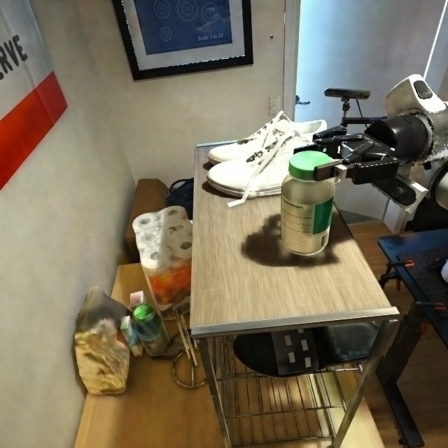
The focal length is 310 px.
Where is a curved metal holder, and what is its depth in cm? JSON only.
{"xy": [179, 383], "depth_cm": 100.5}
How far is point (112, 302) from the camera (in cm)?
112.0
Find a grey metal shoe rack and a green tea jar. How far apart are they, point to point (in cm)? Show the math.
Grey metal shoe rack: pixel (304, 295), depth ~ 48.4 cm
Green tea jar: pixel (148, 323), depth ~ 101.4 cm
Offset in the image plane ~ 42.7 cm
Depth offset = 101.4 - 48.4 = 53.0 cm
Straight-line distance = sqrt(offset in the image plane**2 + depth offset**2) = sqrt(42.7**2 + 53.0**2) = 68.1 cm
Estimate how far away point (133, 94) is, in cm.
170.8
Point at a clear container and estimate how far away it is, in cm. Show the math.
Pixel: (316, 201)
Opposite edges: (280, 213), (331, 218)
Span in pixels = sqrt((331 - 280)**2 + (218 - 213)**2) = 51 px
Real span ~ 7.7 cm
Distance from the camera = focal length * real span / span in pixels = 310 * 7.7 / 51 = 46.8 cm
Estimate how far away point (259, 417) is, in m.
0.919
